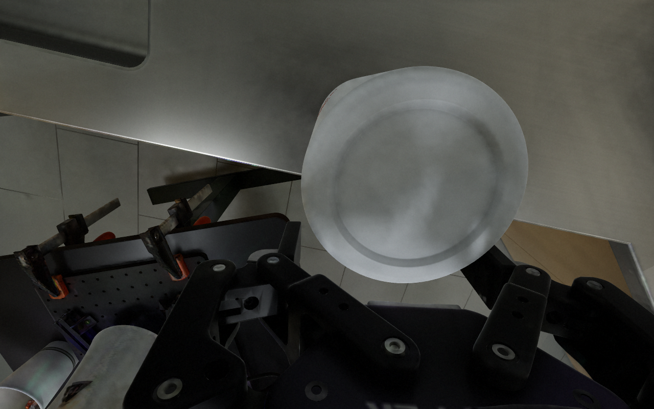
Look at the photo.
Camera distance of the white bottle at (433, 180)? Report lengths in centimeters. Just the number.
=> 12.1
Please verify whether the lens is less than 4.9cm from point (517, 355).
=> no
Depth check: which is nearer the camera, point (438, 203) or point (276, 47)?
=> point (438, 203)
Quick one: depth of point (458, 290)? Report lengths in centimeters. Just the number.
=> 144.2
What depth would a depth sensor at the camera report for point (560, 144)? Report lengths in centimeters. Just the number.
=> 34.4
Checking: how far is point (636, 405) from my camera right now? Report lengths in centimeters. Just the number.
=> 7.6
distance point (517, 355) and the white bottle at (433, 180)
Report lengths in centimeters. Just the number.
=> 6.6
